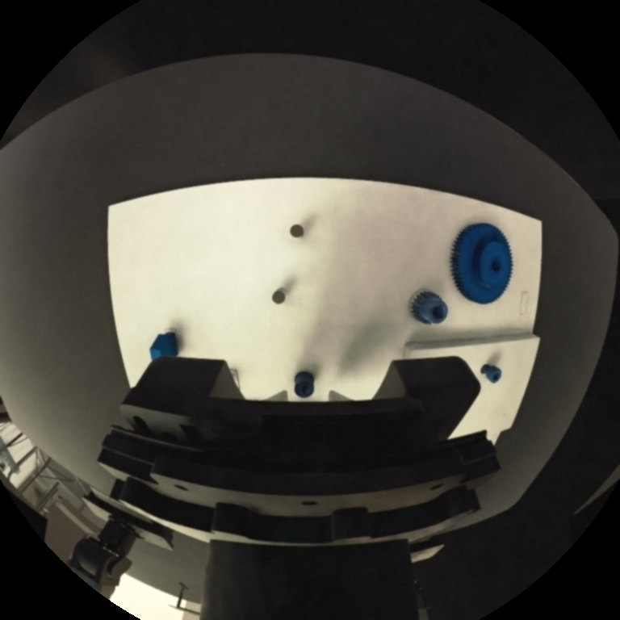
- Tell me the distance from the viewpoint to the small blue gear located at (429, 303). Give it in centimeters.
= 14.1
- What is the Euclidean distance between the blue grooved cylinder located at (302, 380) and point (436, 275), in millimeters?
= 119
